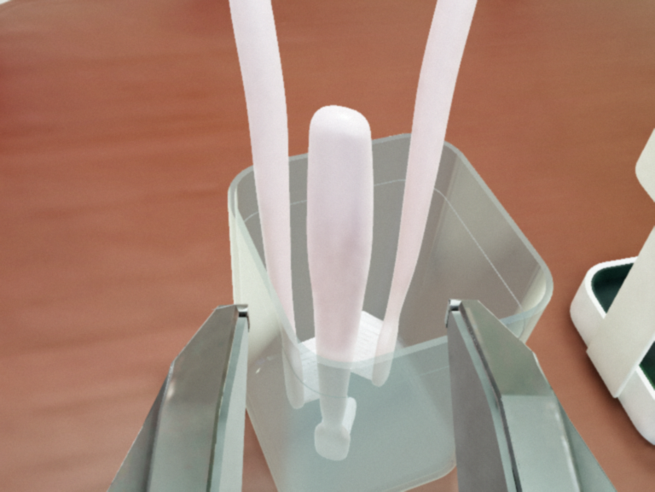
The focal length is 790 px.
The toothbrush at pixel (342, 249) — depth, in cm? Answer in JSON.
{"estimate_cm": 14.1}

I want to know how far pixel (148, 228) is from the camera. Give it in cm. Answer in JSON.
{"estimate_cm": 34.5}

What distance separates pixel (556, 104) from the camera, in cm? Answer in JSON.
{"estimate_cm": 43.4}

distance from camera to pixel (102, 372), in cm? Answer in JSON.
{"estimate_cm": 29.5}

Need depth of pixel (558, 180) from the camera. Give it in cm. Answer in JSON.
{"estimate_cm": 39.2}

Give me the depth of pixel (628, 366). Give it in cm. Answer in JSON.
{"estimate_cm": 29.4}

